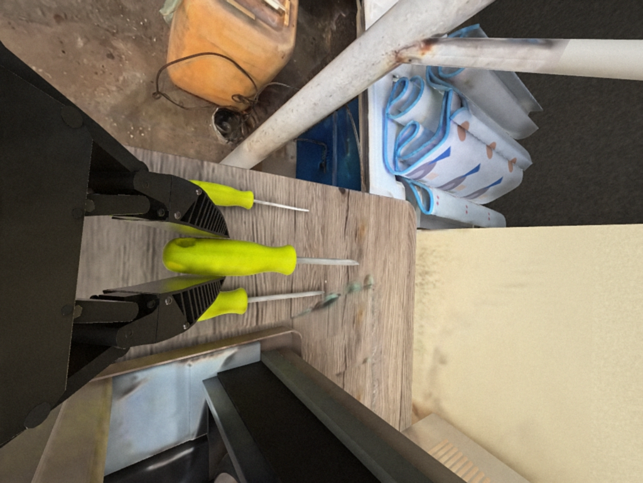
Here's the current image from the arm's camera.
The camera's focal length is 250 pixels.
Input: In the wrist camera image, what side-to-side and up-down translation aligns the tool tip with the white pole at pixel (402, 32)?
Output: 17.6 centimetres right; 31.2 centimetres up
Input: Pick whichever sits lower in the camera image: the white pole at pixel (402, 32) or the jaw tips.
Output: the jaw tips
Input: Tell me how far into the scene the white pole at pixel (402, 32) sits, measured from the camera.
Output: 34.9 centimetres
